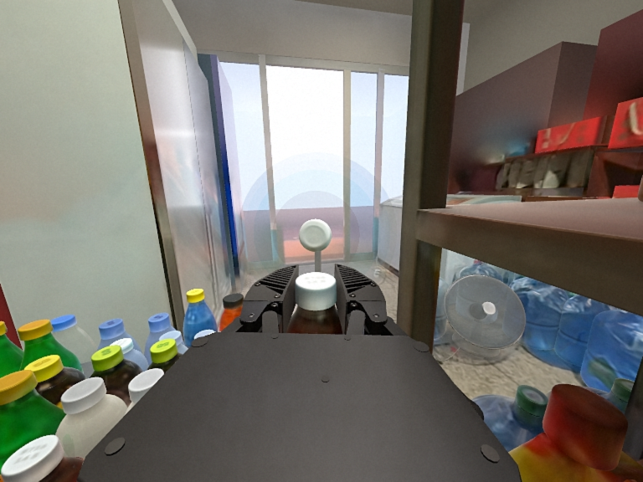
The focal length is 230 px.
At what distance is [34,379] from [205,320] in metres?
0.217

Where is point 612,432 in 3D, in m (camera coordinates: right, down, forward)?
(0.189, 0.124, 0.150)

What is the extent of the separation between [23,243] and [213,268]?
76.4cm

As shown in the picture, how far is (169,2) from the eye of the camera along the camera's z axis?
1175 mm

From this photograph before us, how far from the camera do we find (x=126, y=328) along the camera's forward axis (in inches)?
36.22

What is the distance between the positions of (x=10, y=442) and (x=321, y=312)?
0.343 m

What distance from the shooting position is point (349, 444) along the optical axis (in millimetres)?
46

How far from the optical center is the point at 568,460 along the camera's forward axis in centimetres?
16.3

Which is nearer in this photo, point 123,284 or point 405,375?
point 405,375

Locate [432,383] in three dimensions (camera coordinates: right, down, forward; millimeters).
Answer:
(29, 38, 61)

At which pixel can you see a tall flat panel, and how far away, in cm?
(158, 34), 90.1 cm

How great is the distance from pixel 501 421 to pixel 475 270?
127.7 cm

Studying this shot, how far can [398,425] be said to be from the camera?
5.0 cm

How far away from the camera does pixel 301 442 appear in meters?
0.046

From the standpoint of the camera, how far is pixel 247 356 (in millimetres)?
69

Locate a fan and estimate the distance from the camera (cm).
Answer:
(501, 320), 124.6 cm

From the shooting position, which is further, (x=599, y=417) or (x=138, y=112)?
(x=138, y=112)

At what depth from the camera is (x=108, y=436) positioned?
0.152 feet

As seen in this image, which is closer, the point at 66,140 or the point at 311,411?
the point at 311,411
